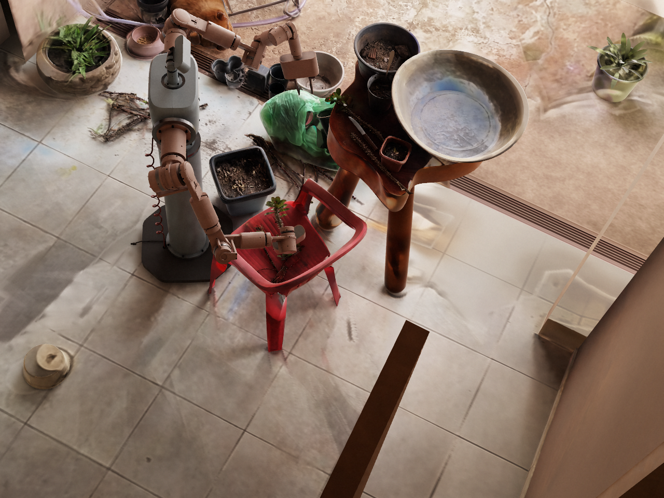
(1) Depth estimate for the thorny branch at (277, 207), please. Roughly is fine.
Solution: About 392 centimetres
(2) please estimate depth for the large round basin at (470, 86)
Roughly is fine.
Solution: About 399 centimetres
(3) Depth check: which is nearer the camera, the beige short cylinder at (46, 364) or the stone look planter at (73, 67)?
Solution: The beige short cylinder
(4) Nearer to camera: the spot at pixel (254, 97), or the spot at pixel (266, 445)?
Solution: The spot at pixel (266, 445)
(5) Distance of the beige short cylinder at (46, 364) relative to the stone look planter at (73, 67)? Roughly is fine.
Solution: About 169 centimetres
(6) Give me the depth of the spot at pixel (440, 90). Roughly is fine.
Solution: About 400 centimetres
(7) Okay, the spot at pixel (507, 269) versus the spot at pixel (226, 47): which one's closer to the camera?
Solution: The spot at pixel (226, 47)
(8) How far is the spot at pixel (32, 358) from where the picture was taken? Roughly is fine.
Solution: About 394 centimetres
